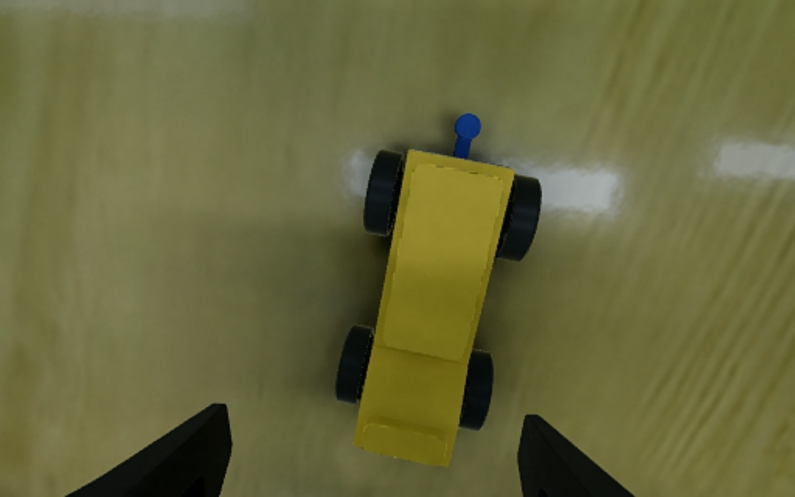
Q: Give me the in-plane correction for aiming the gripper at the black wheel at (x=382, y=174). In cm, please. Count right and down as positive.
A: [0, -5]
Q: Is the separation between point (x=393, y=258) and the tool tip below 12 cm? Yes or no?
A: Yes.
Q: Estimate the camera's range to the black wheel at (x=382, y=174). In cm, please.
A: 13
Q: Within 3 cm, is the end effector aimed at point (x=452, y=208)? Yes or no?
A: No.
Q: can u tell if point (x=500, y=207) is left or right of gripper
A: right
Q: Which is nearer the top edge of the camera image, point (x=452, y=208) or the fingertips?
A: Point (x=452, y=208).
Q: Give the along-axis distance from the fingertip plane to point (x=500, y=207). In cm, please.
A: 5
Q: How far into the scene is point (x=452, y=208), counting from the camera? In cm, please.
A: 13
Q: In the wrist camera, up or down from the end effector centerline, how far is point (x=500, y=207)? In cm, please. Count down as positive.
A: -4
